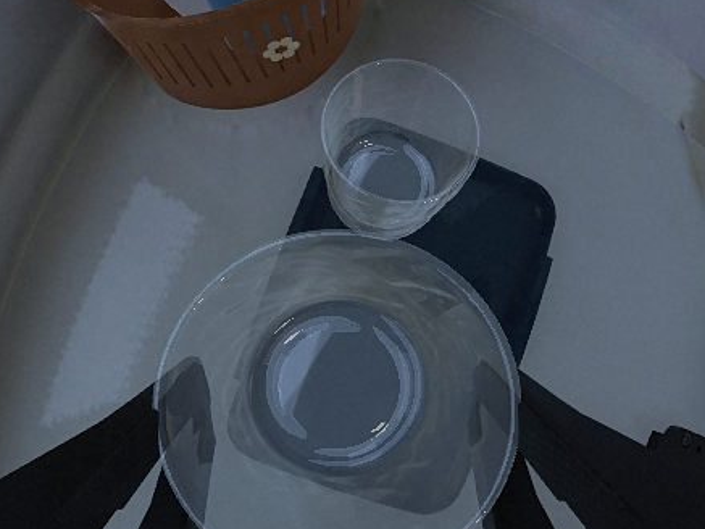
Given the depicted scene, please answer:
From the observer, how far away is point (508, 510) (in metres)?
0.079

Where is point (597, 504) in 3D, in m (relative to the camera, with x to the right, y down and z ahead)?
(0.032, 0.032, 0.045)

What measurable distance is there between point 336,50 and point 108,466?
0.271 metres

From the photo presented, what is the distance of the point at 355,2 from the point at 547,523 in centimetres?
27.6

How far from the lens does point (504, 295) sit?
0.258 metres

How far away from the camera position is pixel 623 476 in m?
0.047

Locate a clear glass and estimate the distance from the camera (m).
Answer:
(342,463), 0.141 m

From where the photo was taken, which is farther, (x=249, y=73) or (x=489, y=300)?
(x=489, y=300)

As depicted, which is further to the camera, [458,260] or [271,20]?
[458,260]

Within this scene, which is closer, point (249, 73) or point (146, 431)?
point (146, 431)

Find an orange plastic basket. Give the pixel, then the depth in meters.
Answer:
(262, 78), 0.240 meters

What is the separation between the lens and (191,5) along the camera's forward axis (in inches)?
9.33

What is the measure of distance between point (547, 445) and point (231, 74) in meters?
0.240

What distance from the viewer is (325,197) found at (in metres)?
0.260

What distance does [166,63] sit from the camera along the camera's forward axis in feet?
0.705

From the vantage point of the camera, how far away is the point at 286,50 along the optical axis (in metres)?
0.222

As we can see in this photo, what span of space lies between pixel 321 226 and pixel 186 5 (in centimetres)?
17.2

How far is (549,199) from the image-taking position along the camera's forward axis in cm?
25.3

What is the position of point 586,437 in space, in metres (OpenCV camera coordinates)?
(0.037, 0.027, 0.058)
